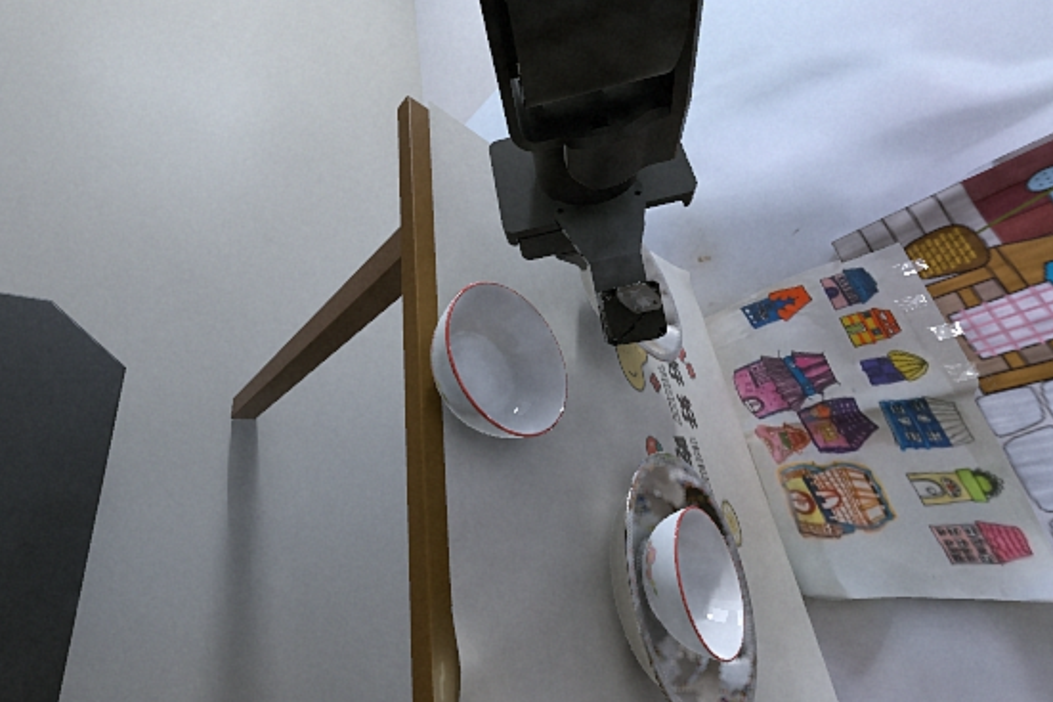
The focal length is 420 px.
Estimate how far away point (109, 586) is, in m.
0.515
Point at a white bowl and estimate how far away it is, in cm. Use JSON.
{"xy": [478, 345], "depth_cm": 24.6}
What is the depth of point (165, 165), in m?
0.752
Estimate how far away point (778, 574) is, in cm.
44.3
